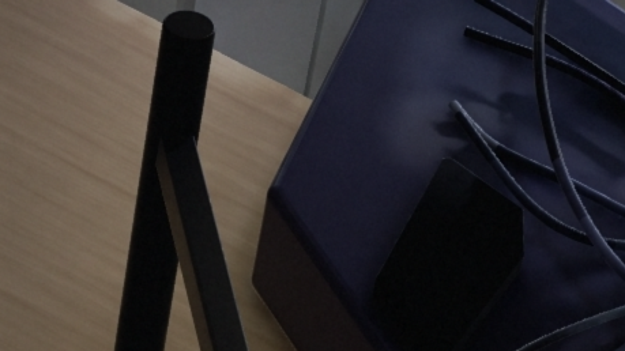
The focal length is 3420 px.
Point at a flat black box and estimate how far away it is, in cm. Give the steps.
Location: (455, 276)
Edges: (400, 235), (495, 303)
Size in the image = sqrt((495 - 400)**2 + (303 - 235)**2) = 117 px
Physical size ~ 8.7 cm
Distance from the camera = focal length * physical size / size in the image = 3420 * 8.7 / 117 = 254.3 cm
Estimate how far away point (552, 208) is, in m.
2.55
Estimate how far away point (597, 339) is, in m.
2.45
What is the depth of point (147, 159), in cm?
208.3
